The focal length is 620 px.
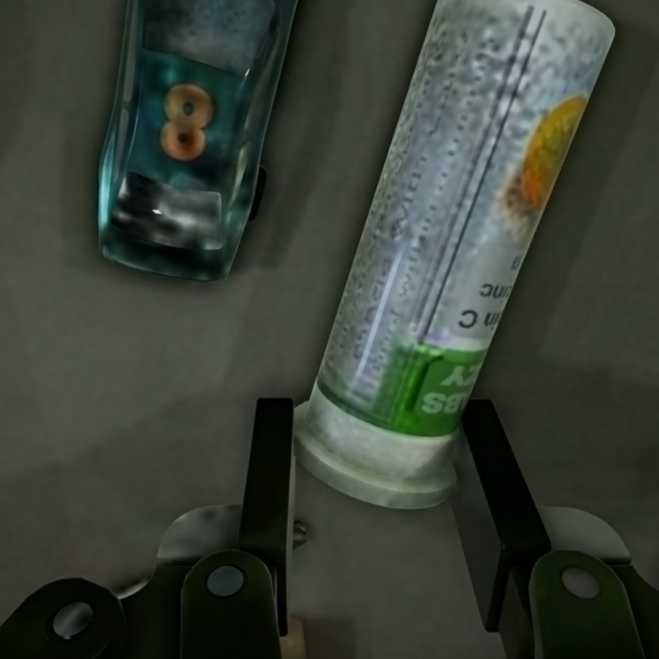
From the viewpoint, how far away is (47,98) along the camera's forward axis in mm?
109

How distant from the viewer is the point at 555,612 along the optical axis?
0.078m

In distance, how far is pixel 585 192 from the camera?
0.128 meters

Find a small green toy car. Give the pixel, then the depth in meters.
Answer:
(192,138), 0.096 meters

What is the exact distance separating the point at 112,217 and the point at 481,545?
0.082 metres

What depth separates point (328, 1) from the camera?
10.9 centimetres

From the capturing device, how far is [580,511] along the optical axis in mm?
99

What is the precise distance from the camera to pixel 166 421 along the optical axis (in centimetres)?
13.7

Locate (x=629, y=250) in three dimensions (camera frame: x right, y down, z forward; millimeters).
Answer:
(64, -17, 135)

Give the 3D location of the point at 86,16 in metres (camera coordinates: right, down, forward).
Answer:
(-0.041, -0.053, 0.105)

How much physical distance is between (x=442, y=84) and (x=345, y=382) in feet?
0.167

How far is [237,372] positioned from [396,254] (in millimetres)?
50

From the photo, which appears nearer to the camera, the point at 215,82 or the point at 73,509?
the point at 215,82

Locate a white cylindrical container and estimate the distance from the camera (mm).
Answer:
(488, 141), 93 mm

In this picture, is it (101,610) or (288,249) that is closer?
(101,610)

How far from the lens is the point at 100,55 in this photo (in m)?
0.107

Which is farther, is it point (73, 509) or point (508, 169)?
point (73, 509)

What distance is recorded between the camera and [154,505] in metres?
0.145

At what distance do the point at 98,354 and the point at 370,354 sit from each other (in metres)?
0.060
